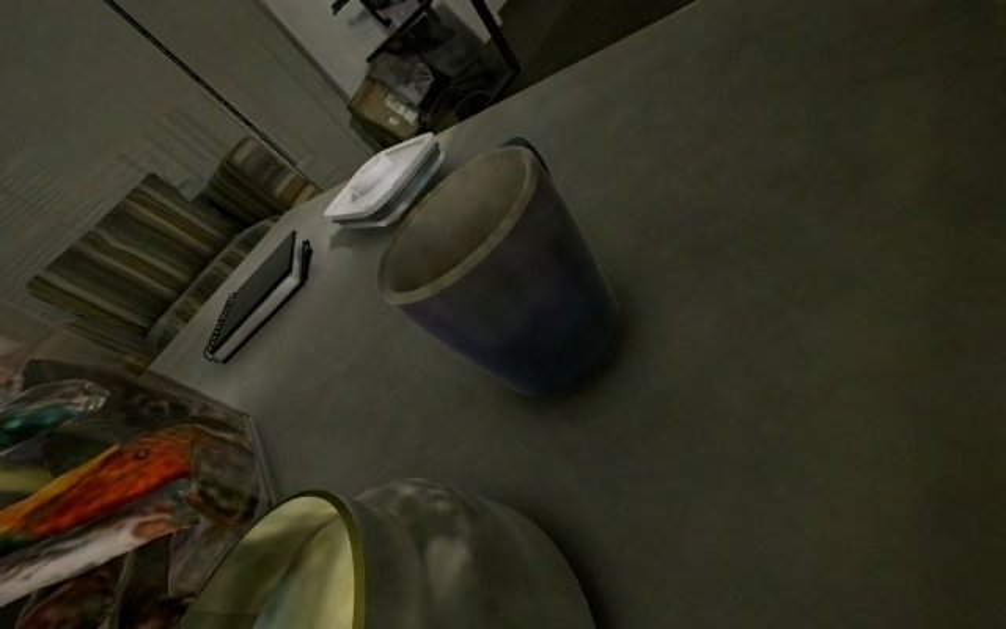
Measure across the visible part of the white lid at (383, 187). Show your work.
Actual span ≈ 13.0 cm
Edges: (351, 227), (429, 132)
Apparent span = √((429 - 351)² + (227 - 132)²) = 123 px
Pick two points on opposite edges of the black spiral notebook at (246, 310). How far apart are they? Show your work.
Actual span ≈ 19.1 cm
Edges: (204, 354), (309, 246)
Apparent span = √((309 - 204)² + (354 - 246)²) = 151 px
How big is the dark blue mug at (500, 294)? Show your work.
Actual span ≈ 8.4 cm
Edges: (438, 185), (557, 394)
Apparent span = √((557 - 438)² + (394 - 185)²) = 241 px
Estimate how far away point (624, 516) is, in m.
0.098
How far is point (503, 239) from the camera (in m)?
0.086
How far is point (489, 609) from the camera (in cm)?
6.3
